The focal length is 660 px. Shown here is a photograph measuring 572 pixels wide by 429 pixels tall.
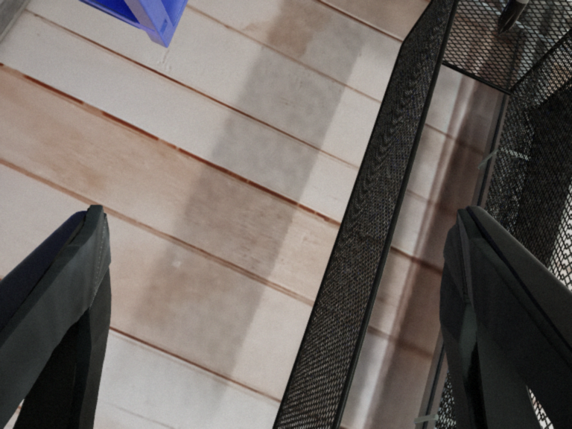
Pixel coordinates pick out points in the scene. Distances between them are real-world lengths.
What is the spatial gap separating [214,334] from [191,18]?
0.827ft

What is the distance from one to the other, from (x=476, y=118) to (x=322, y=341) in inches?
11.52

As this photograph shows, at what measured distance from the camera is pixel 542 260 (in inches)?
15.20

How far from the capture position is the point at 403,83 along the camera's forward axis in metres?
0.459

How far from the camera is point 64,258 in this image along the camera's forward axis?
0.099 meters

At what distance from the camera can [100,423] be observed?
41.0 cm

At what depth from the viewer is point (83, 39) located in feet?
1.626

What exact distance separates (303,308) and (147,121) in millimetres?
178

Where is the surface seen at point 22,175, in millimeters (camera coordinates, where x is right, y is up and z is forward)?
(-177, 26, 447)

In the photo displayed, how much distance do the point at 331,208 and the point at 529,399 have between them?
405 millimetres

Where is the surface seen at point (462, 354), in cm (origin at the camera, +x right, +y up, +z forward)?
(2.9, -2.3, 10.9)

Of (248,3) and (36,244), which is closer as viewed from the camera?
(36,244)

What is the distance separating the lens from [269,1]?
559mm

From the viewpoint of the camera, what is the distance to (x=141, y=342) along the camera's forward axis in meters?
0.434

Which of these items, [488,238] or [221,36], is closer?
[488,238]

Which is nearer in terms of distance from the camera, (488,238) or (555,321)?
(555,321)

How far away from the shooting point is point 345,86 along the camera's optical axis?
55.0 cm
